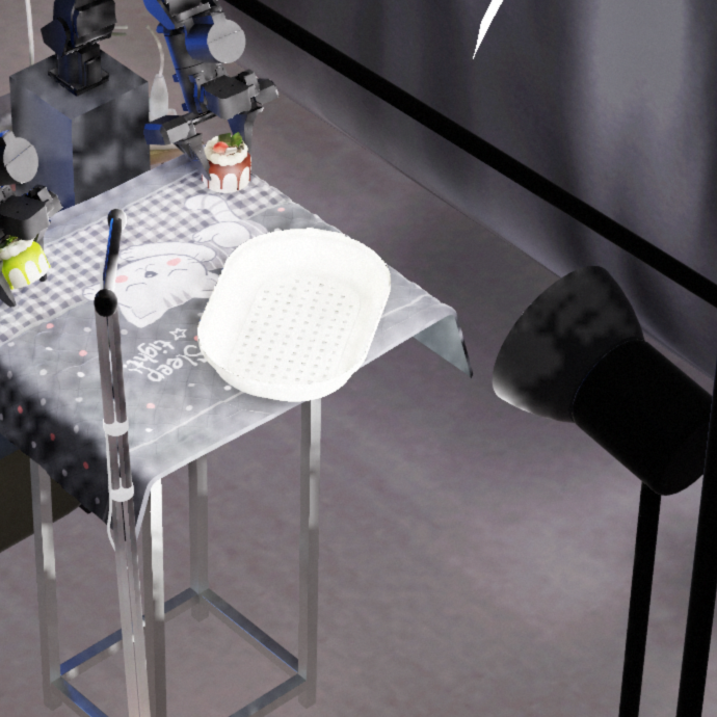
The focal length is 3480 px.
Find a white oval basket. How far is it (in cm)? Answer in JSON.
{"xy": [295, 340], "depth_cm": 448.0}
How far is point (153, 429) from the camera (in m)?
4.35
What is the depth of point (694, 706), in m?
2.97
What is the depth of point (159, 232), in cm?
465.7
